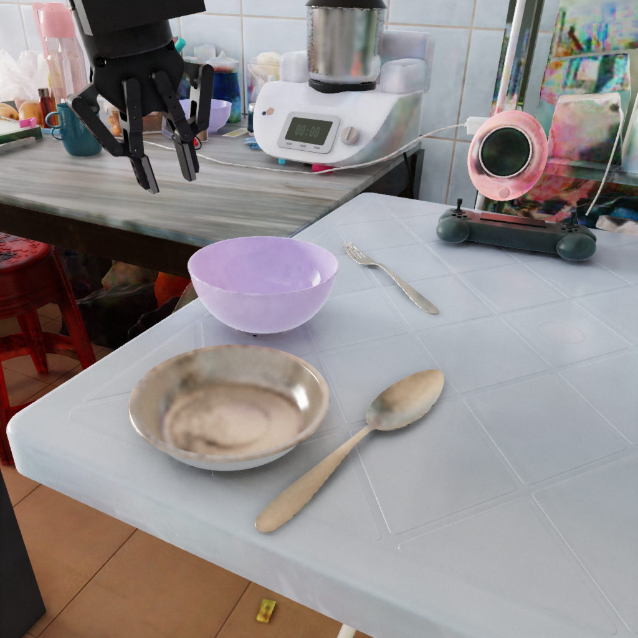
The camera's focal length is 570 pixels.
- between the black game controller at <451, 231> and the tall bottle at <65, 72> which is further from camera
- The tall bottle
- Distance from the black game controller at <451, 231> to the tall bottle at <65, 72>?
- ~980 millimetres
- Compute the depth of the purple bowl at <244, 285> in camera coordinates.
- ~643 millimetres
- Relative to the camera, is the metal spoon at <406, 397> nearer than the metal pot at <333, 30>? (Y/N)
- Y
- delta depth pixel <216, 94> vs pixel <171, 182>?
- ~457 millimetres
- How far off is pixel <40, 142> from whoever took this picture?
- ~1295 millimetres
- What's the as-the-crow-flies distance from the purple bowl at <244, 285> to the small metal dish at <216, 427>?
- ~232 millimetres
